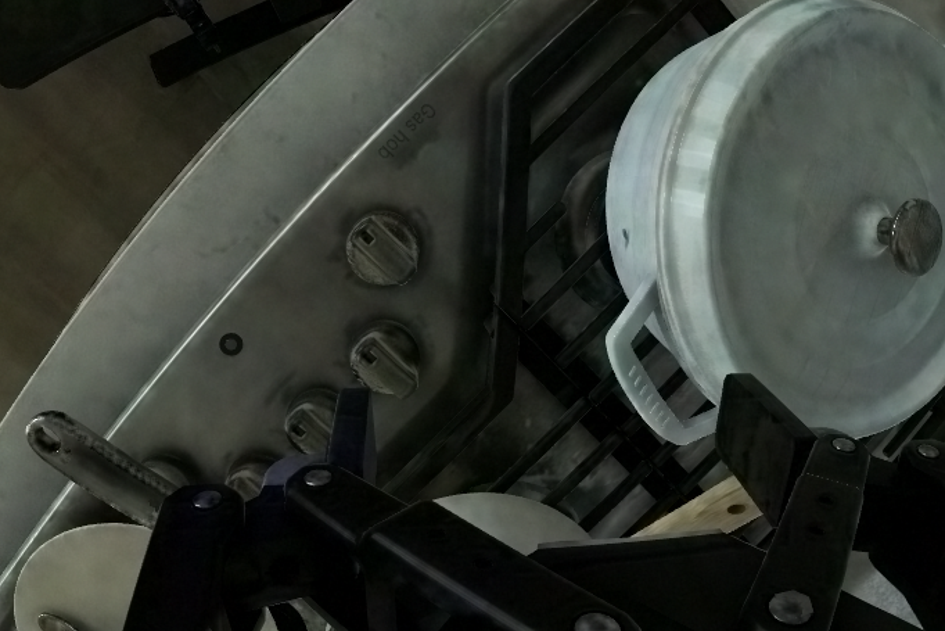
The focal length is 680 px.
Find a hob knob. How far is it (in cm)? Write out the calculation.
Position in the image: (370, 358)
Edges: (384, 318), (384, 393)
Span in the image = 393 - 318 = 75 px
Actual span ~ 4.7 cm
Depth = focal length * actual span / span in the image = 680 * 4.7 / 75 = 42.6 cm
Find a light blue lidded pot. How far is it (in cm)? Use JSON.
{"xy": [638, 193], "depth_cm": 31.5}
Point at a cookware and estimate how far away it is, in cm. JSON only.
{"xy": [787, 244], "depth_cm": 28.8}
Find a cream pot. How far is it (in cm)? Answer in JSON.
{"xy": [133, 490], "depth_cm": 28.1}
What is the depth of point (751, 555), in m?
0.094
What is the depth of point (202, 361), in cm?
42.9
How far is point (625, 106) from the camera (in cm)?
43.4
